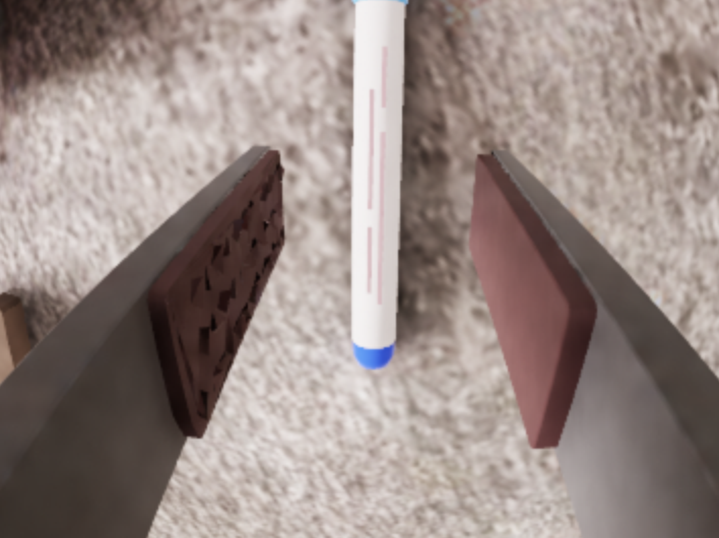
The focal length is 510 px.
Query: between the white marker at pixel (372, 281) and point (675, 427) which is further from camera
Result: The white marker at pixel (372, 281)
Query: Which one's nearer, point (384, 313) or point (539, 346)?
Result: Point (539, 346)
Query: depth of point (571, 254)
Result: 5.0 centimeters
